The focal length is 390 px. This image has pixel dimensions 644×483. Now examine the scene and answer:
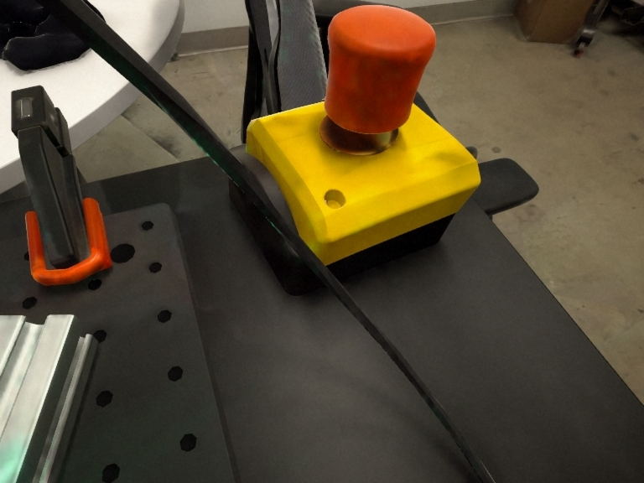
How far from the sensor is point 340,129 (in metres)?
0.164

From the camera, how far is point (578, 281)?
1.161 m

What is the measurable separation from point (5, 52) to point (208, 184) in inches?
16.21

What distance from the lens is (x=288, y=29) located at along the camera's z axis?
0.426m

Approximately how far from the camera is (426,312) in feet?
0.588

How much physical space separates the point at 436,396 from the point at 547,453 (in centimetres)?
4.4

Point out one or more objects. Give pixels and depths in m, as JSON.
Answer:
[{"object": "emergency stop button", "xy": [380, 90], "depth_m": 0.132}]

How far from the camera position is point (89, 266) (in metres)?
0.161

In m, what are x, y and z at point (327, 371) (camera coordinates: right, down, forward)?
(0.002, 0.054, 0.161)

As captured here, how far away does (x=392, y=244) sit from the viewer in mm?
181

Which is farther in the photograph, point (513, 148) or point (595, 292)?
point (513, 148)

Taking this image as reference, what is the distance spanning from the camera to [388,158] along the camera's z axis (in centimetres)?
15.7

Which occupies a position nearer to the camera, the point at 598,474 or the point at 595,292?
the point at 598,474

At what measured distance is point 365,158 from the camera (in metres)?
0.156

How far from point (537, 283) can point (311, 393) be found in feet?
0.405

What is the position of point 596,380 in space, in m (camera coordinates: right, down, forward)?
(0.117, 0.059, 0.165)

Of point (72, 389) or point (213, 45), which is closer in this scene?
point (72, 389)

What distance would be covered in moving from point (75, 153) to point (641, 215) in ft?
6.511
